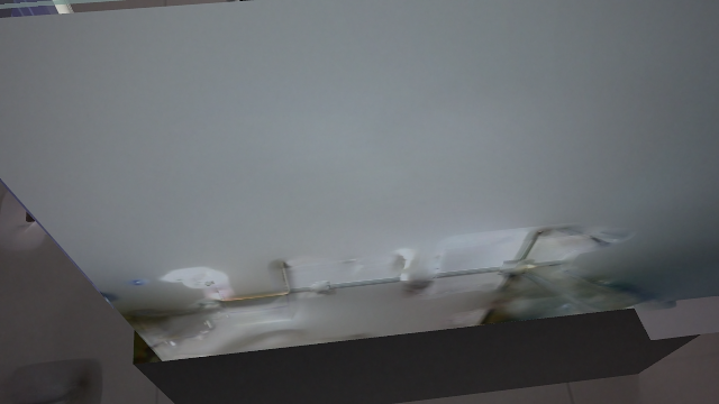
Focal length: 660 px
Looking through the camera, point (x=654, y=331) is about 1.32 metres away.
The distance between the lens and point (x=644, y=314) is 1.34 metres.
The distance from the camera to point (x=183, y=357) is 1.27 metres.
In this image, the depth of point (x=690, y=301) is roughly 1.35 metres.
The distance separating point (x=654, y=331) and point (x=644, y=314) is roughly 0.04 metres.
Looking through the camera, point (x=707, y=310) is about 1.35 metres away.
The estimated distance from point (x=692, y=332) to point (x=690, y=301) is 0.07 metres.
